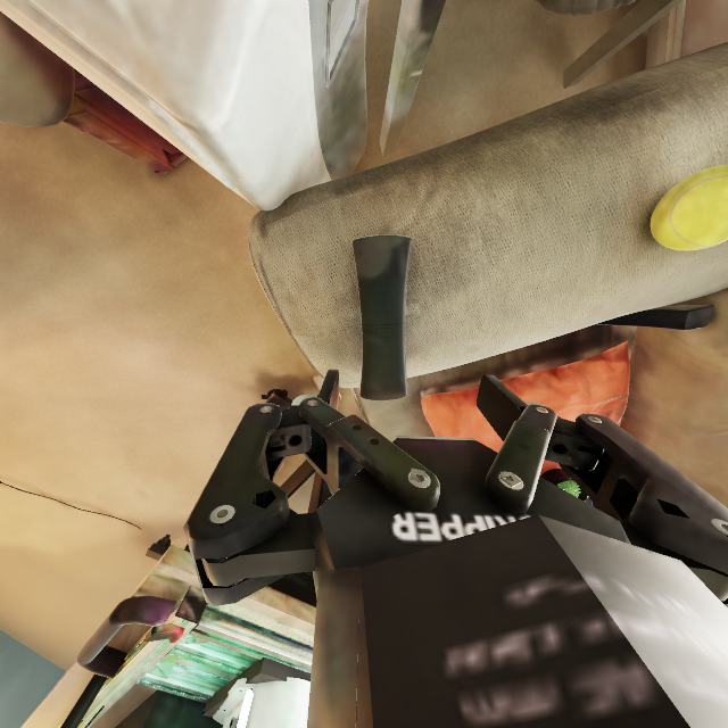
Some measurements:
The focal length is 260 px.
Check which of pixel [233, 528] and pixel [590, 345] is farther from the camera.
pixel [590, 345]
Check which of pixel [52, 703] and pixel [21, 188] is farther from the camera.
pixel [21, 188]
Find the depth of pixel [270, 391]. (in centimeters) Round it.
105 cm
